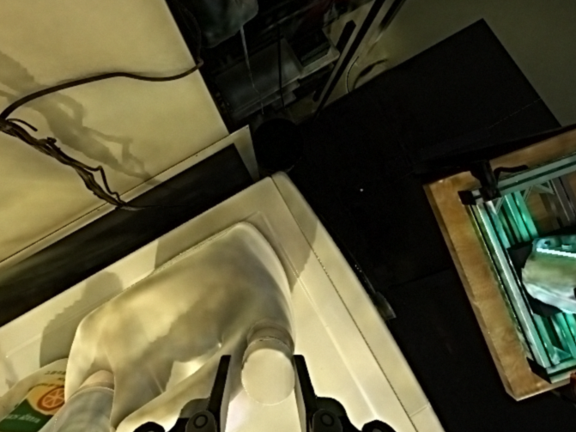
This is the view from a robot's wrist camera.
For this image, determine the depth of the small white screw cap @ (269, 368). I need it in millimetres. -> 130 millimetres.
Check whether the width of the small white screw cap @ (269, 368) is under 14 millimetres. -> No.
